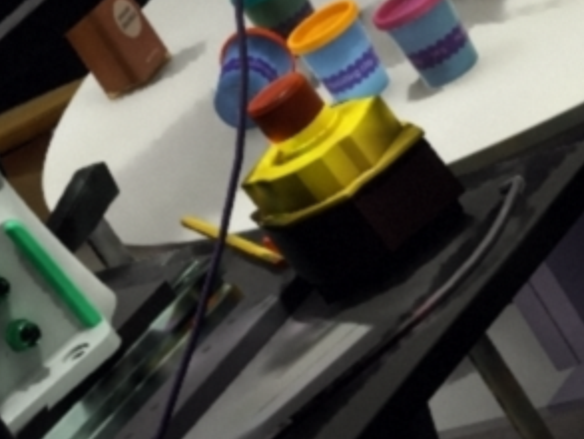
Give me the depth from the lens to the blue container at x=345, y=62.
2.28 metres from the camera.

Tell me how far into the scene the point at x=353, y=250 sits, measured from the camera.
Roughly 1.90 metres.

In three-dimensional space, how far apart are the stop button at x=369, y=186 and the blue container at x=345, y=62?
They're about 0.39 metres apart.

